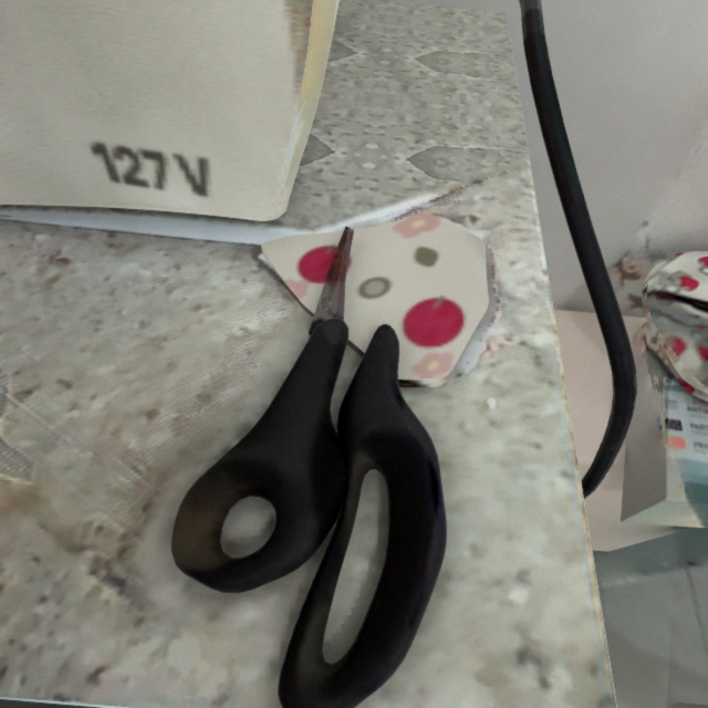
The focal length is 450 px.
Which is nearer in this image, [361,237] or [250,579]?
[250,579]

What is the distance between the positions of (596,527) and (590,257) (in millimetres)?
697

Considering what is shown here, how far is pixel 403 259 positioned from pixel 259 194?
0.056 m

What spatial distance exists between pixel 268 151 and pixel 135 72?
0.129 ft

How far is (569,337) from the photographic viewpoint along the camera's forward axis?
530 millimetres

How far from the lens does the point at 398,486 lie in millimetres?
116

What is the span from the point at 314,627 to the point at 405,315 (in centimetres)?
9.4

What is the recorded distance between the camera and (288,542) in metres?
0.109

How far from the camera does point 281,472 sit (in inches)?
4.61

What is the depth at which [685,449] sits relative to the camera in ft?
1.274

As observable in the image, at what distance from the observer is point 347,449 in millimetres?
121

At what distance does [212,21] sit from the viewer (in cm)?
10.8

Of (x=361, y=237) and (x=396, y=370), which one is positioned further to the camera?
(x=361, y=237)

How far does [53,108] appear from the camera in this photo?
0.438 ft

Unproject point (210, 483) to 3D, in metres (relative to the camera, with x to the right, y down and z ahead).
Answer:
(-0.037, 0.033, 0.115)

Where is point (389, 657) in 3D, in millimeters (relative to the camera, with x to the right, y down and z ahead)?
(8, 67, 98)

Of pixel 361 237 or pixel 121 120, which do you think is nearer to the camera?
pixel 121 120
